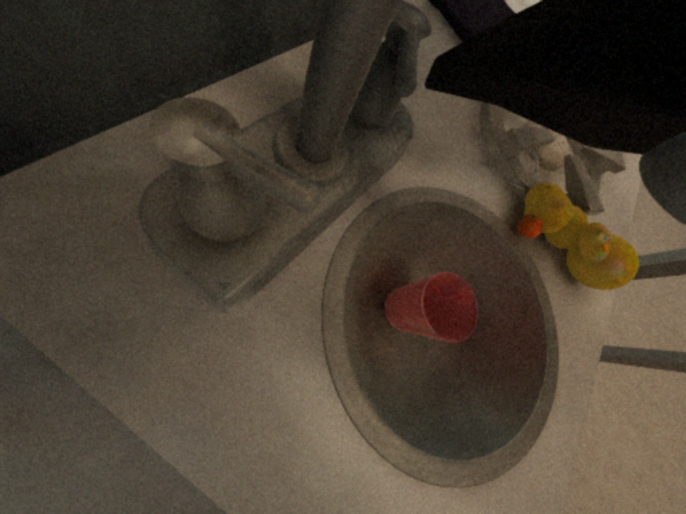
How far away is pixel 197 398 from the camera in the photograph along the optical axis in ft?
0.284

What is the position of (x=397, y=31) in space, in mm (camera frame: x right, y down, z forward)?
(22, -90, 91)

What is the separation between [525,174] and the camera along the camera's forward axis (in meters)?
0.172

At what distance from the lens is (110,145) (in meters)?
0.098

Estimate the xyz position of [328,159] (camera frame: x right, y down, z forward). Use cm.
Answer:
(-0.7, -4.6, 10.7)

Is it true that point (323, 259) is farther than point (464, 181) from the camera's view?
No

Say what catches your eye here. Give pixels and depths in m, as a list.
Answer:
- sink bowl [473,395]: 0.154 m
- spout [327,87]: 0.071 m
- red cup [457,307]: 0.156 m
- yellow toy [588,259]: 0.152 m
- tap handle [217,166]: 0.057 m

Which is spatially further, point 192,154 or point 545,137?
point 545,137

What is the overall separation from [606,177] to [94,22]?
0.382 m

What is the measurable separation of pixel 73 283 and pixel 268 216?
0.242 feet

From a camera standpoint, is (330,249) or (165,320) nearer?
(165,320)

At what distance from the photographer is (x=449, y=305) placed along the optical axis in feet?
0.531

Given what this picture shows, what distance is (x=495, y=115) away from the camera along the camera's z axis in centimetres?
17.8

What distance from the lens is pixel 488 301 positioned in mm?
181

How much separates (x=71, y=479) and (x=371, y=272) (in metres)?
0.154

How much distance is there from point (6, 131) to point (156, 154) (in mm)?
41

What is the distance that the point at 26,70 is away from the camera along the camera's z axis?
0.241ft

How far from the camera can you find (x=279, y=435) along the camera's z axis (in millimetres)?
92
